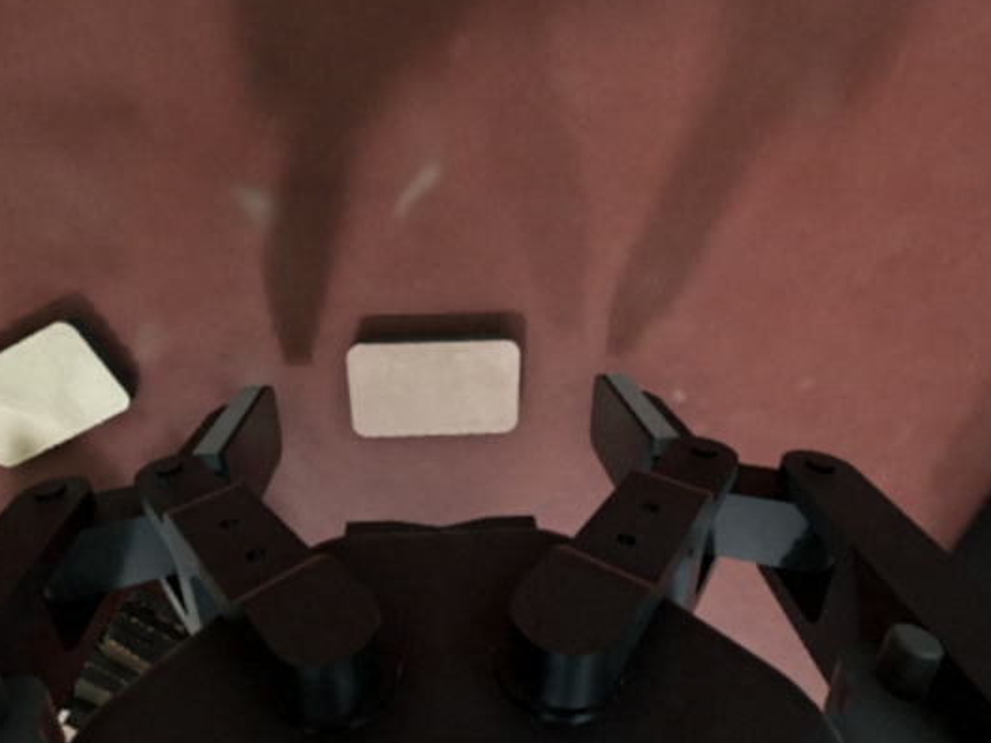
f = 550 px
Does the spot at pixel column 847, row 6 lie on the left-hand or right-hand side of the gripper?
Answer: Should be right.
